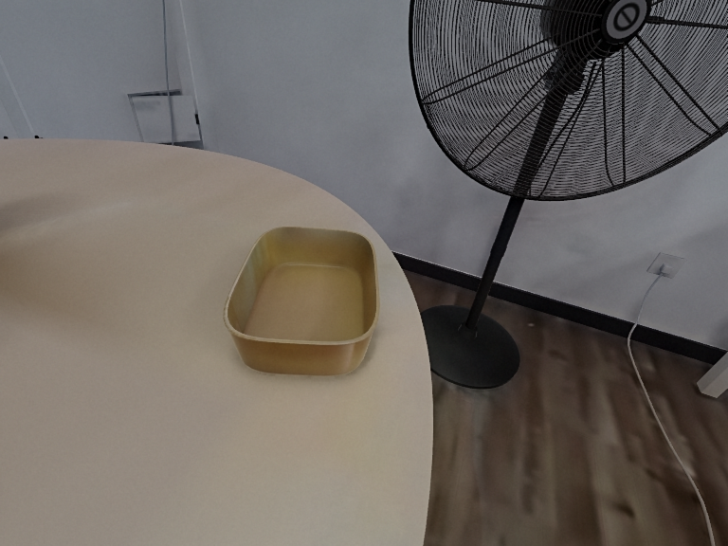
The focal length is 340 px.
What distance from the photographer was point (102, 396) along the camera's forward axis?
0.234 metres

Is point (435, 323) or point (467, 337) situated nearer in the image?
point (467, 337)

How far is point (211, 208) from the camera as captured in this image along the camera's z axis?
484 millimetres

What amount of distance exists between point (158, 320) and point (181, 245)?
13.2cm

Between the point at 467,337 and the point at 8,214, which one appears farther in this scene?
the point at 467,337

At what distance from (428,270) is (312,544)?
1534 millimetres

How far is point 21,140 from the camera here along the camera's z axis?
0.638 meters

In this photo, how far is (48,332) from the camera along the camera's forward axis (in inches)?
10.85

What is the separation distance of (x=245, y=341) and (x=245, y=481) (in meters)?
0.084

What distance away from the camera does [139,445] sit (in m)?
0.210

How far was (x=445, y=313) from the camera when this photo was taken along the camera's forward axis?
55.62 inches

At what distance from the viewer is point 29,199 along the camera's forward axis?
45.5cm

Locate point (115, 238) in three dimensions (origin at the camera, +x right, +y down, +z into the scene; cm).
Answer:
(-29.5, -4.1, 39.7)

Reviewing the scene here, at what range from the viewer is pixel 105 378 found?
0.807ft

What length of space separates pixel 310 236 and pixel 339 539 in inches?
10.52

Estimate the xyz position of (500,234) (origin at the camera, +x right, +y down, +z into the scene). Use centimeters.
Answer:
(42.6, -12.0, 105.1)

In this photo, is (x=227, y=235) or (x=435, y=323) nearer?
(x=227, y=235)
